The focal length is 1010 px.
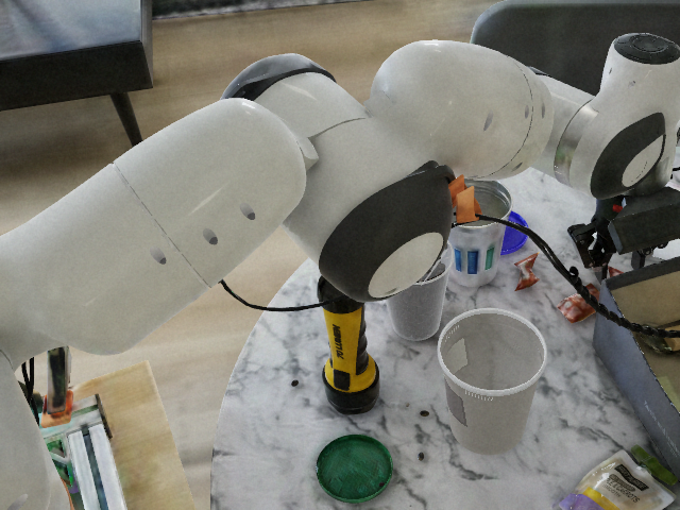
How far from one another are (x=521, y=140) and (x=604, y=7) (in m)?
0.965

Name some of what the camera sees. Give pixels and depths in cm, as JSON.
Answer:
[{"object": "green lid", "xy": [359, 476], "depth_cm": 112.6}, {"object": "twisted reddish-brown packet", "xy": [526, 281], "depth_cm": 130.0}, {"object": "plastic cup", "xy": [482, 411], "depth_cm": 106.6}]

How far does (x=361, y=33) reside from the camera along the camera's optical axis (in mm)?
3099

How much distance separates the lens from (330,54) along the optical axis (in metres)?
3.029

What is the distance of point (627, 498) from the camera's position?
3.475 feet

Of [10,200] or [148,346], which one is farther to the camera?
[10,200]

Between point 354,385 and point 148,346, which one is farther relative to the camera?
point 148,346

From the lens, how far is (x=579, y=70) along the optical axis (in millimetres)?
1806

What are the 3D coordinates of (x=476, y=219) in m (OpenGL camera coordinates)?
(0.107, 0.028, -0.790)

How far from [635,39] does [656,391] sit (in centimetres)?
36.8

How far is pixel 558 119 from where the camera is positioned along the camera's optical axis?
1.033 meters

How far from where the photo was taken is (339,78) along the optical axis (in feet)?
9.652

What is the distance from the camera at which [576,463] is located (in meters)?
1.122

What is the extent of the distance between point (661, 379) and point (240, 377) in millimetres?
503

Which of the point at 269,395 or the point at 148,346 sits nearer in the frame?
the point at 269,395

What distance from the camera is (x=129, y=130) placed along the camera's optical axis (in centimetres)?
261.7

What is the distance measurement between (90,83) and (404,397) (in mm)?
1516

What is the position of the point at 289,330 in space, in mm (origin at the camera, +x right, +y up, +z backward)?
(-64, -97, -1287)
